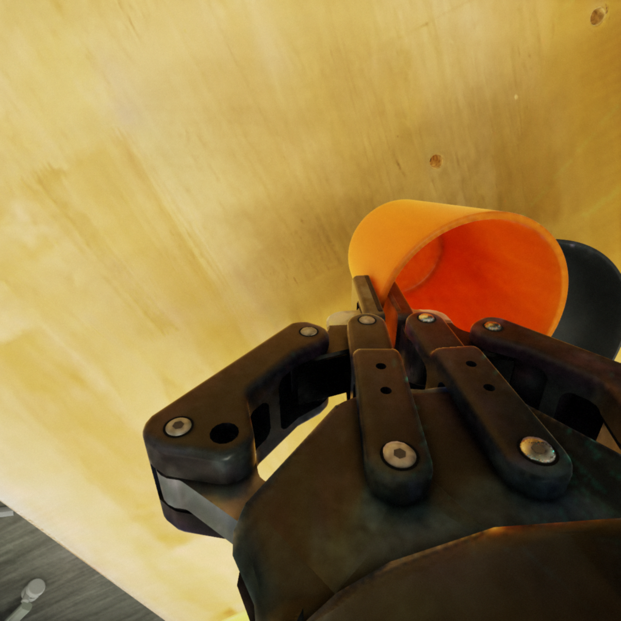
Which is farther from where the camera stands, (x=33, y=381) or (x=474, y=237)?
(x=33, y=381)

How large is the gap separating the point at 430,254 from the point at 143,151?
0.610 ft

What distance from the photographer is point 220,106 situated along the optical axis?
0.828 ft

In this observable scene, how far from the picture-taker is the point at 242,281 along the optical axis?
0.306 metres

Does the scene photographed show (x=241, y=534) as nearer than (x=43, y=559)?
Yes

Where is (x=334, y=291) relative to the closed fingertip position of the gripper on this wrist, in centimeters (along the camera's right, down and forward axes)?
(-0.6, -0.9, 15.0)

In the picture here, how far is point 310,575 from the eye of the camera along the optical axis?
0.061 meters

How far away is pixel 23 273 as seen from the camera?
0.278m

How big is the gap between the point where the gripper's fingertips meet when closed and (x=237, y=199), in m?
0.148

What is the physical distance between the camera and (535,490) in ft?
0.233

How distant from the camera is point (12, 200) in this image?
257mm

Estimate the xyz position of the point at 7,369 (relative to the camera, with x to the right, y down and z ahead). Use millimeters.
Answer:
(-226, 44, 308)

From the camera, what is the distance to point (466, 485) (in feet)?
0.246

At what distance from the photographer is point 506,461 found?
7.4 cm

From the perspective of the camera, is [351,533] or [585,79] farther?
[585,79]

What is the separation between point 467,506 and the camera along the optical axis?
0.071 metres

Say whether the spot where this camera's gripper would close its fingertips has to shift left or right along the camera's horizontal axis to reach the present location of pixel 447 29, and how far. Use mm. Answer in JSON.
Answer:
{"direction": "right", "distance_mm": 59}

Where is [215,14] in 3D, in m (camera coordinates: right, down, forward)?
(-0.054, -0.166, 0.231)

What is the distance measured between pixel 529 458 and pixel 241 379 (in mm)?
63

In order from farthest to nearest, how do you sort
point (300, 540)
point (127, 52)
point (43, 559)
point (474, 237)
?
point (43, 559) > point (127, 52) > point (474, 237) > point (300, 540)

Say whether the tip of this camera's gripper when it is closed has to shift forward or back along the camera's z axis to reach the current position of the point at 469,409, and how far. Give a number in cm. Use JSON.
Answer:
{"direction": "back", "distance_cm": 8.5}

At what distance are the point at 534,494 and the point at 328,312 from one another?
0.859ft

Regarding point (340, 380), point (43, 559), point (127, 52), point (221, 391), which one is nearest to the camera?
point (221, 391)

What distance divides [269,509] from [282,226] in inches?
9.47

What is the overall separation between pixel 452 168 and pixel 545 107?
0.073 metres

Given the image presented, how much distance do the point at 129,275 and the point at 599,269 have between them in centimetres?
32.9

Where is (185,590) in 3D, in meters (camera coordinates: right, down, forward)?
(-0.140, 0.313, 0.461)
